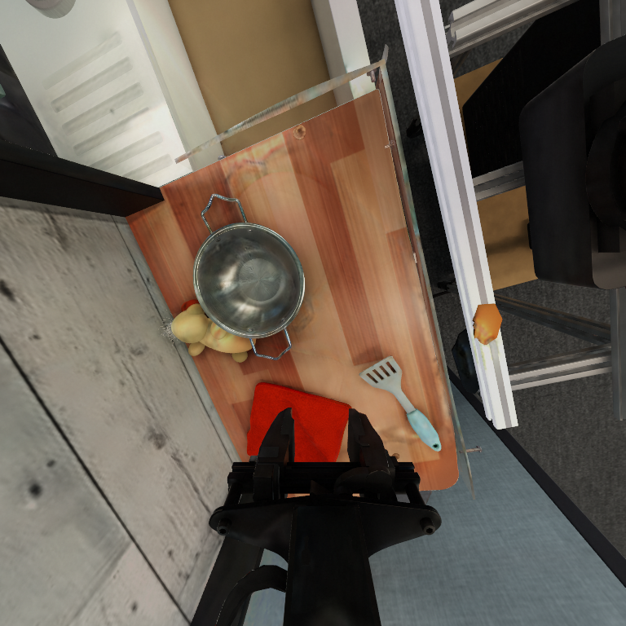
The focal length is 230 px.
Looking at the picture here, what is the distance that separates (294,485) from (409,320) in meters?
0.160

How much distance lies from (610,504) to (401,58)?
5.244 feet

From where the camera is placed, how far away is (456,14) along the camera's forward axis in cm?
17.0

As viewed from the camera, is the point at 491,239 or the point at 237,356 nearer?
the point at 237,356

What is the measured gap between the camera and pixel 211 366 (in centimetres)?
24.9

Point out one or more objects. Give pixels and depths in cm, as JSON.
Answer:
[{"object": "silver metal pan", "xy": [248, 299], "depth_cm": 22.3}, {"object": "slotted spatula", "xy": [427, 438], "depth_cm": 22.9}]

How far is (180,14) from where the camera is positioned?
250mm

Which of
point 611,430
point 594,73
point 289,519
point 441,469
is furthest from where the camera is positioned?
point 611,430

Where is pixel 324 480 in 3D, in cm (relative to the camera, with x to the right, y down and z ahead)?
(0.6, 8.4, 11.4)

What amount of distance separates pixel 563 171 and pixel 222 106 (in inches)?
13.05

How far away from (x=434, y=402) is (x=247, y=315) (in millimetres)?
207

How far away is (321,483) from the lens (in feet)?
0.387

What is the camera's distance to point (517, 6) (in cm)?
16.6

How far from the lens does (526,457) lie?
1.058ft

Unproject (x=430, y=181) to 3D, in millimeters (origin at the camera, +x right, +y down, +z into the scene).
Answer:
(325, -363, 628)

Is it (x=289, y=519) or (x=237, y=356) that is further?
(x=237, y=356)

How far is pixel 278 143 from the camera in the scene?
187mm

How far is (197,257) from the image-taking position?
0.617 feet
